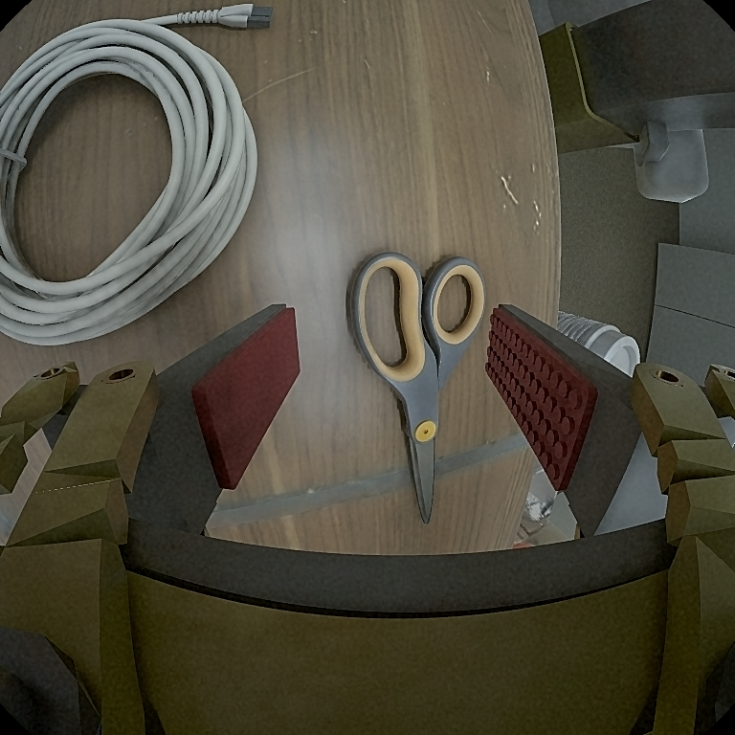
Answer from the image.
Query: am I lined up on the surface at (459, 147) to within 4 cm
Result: no
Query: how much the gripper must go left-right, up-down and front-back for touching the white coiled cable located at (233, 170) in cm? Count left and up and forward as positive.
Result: [5.8, 5.8, 2.0]
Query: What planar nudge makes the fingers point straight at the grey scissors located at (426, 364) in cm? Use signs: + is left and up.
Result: [-2.1, -4.0]
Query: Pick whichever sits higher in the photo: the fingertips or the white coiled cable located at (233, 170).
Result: the white coiled cable located at (233, 170)
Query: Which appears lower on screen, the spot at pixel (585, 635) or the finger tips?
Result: the spot at pixel (585, 635)
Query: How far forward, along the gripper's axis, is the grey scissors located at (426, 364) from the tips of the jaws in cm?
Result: 7.7
